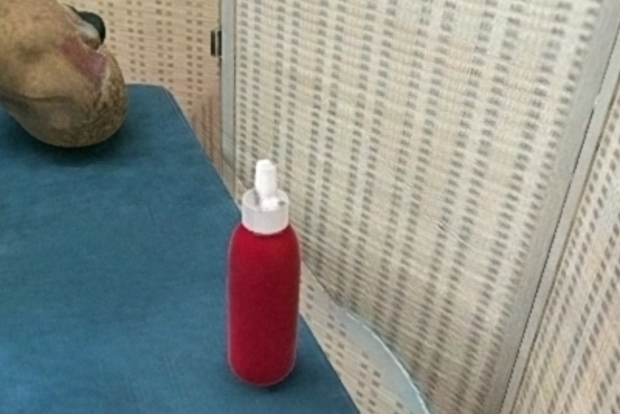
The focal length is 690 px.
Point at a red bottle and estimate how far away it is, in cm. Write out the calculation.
Pixel: (264, 313)
Edge pixels: (228, 303), (299, 303)
Size in pixels = 299 - 228 = 71 px
Real size ≈ 5.2 cm
Depth = focal length × real size / size in pixels = 690 × 5.2 / 71 = 50.5 cm
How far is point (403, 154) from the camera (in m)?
0.752
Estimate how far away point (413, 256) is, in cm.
79.7
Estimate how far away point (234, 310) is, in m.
0.503
